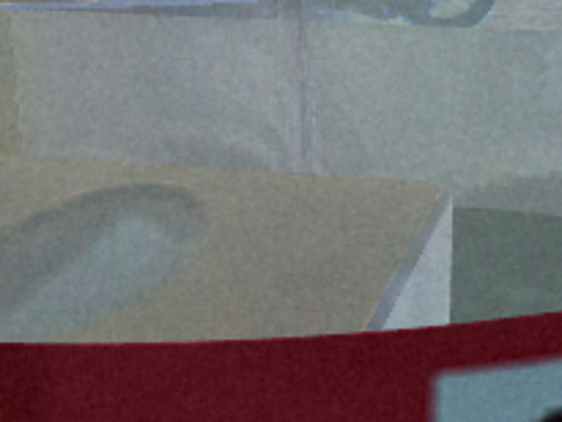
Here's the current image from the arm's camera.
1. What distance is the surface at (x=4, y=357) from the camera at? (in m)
Approximately 0.045 metres
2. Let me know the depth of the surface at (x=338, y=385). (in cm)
Approximately 4.6 centimetres
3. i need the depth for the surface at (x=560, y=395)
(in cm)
Approximately 4.8 centimetres
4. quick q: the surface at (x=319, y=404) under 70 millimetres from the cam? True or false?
True
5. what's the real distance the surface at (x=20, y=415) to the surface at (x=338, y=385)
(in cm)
Approximately 1.0 centimetres
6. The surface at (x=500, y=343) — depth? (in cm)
Approximately 4.7 centimetres
